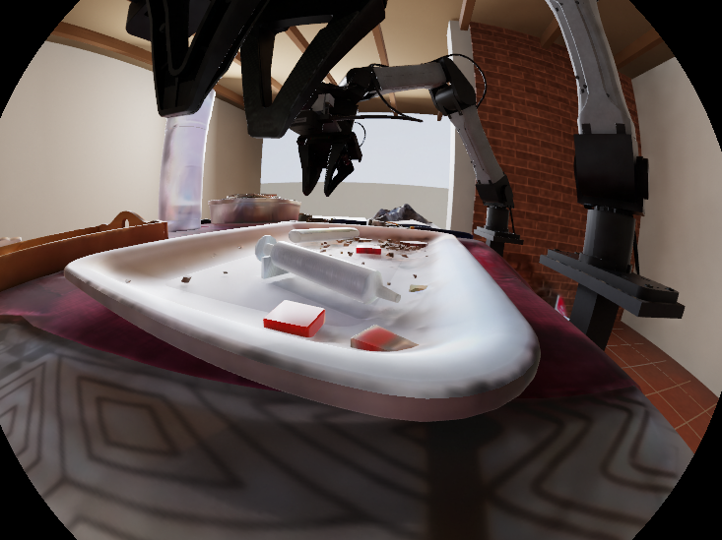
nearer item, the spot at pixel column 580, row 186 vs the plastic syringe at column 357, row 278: The plastic syringe at column 357, row 278.
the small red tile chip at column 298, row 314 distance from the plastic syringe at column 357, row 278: 2.8 cm.
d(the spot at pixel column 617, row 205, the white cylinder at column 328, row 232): 30.8 cm.
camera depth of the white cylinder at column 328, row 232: 25.7 cm.
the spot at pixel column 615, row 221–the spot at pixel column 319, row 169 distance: 43.6 cm.
